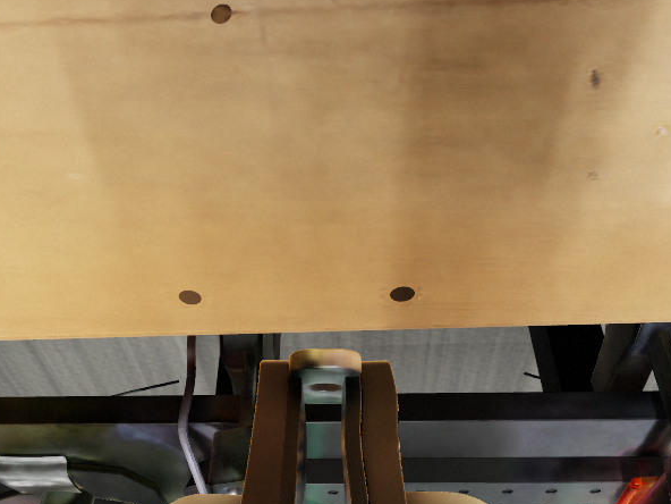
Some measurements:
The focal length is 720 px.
Depth of point column 521, row 300 from the viewer?
Answer: Roughly 274 mm.
Depth of point column 460, row 312 from the viewer?
Answer: Roughly 279 mm.
Depth of point column 297, row 161 from the viewer?
Answer: Roughly 219 mm.
Depth of point column 315, row 50 from the viewer?
Answer: Roughly 190 mm.
Depth of point column 409, row 262 from the viewer?
Answer: Roughly 256 mm.
Depth of point column 130, row 287 from the viewer?
Answer: Roughly 265 mm.
How far does point column 476, row 212 lie from the point of view of this shot?
Answer: I'd say 237 mm.
How far is point column 409, row 262 to point column 130, row 287?
Answer: Just about 104 mm.
